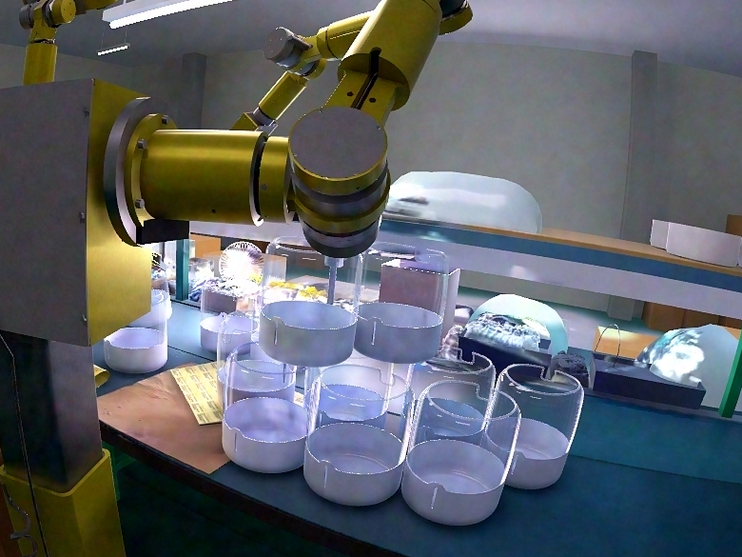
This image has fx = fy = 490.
Operator: Is the width of the clear container at <340, 469> above 400 mm? True or false?
Robot: false
Operator: Pick the nearer of the brown sheet at <160, 414> and the clear container at <340, 469>.
Robot: the clear container
